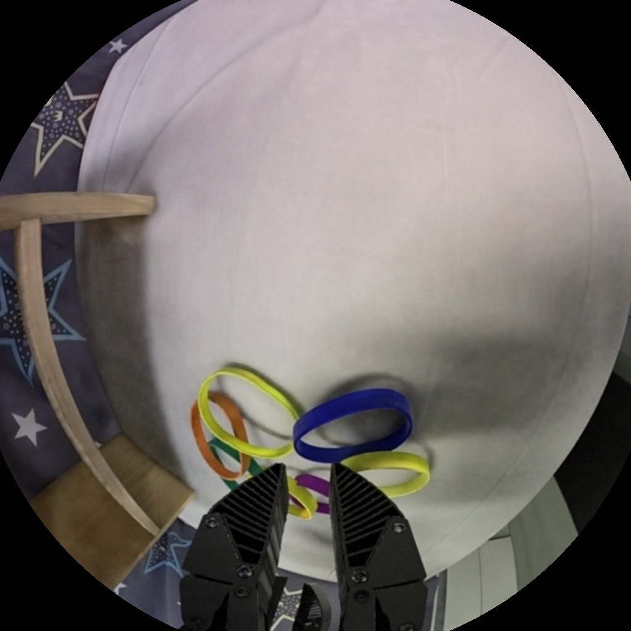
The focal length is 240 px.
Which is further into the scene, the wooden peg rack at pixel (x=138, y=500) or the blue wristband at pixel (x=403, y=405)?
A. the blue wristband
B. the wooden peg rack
B
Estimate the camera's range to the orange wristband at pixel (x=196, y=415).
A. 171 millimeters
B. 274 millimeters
A
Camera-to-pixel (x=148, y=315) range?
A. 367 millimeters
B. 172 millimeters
B
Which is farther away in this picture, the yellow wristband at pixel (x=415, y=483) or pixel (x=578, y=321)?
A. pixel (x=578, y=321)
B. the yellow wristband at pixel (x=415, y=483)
B
